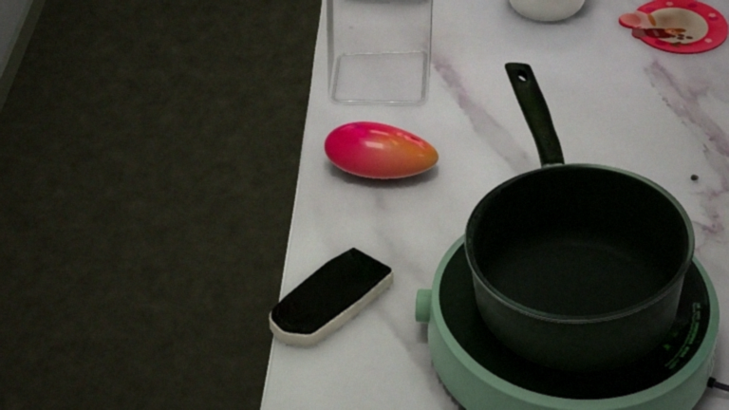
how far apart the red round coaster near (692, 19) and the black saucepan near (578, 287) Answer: about 0.55 m
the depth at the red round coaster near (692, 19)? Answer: about 1.81 m
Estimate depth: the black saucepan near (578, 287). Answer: about 1.39 m
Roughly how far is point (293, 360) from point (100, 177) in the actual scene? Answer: about 1.36 m
